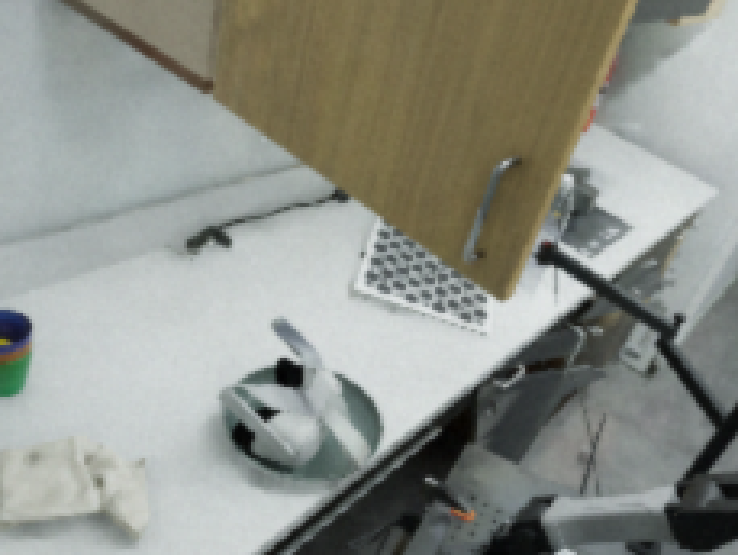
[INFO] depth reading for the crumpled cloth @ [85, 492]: 99.7 cm
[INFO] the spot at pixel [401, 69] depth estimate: 74.0 cm
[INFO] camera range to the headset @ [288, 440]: 109.2 cm
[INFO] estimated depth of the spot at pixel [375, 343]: 143.8 cm
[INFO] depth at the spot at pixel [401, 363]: 140.7 cm
